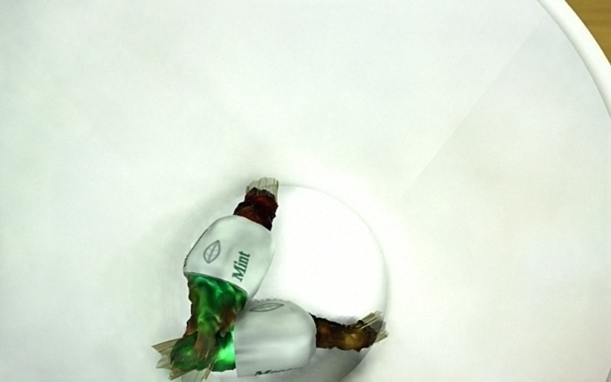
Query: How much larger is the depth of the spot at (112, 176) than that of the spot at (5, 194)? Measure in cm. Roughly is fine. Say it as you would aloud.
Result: Three centimetres.
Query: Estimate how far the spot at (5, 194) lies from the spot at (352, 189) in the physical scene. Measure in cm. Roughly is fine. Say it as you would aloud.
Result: Nine centimetres.
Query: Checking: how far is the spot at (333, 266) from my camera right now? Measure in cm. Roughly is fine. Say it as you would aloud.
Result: Fifteen centimetres.
